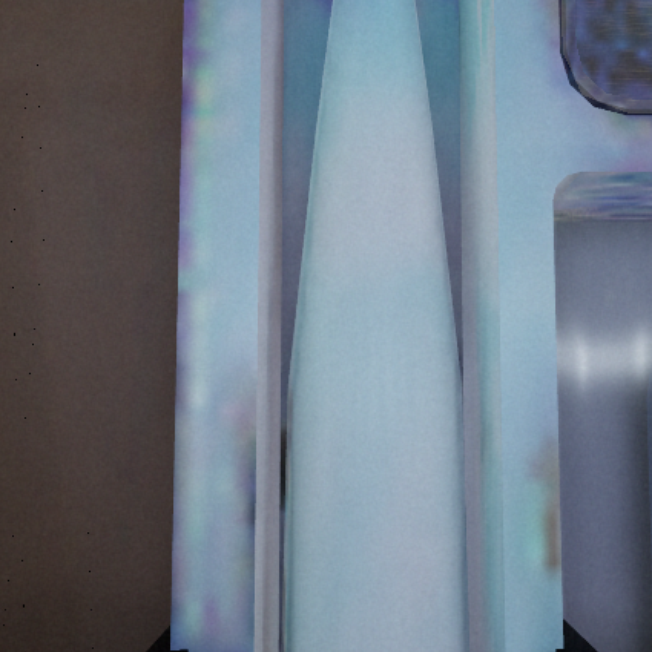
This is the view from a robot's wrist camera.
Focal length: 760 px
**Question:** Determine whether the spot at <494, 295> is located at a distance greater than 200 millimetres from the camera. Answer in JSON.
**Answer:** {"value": false}

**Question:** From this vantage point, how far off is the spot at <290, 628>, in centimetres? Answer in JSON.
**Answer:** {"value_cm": 10.7}

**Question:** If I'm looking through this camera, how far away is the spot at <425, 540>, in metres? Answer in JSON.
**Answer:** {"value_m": 0.102}

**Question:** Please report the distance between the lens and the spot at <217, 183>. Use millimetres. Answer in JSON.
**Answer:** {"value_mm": 105}

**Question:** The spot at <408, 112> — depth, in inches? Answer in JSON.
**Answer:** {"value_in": 4.3}

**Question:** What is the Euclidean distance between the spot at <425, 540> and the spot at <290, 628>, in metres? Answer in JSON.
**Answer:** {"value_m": 0.023}

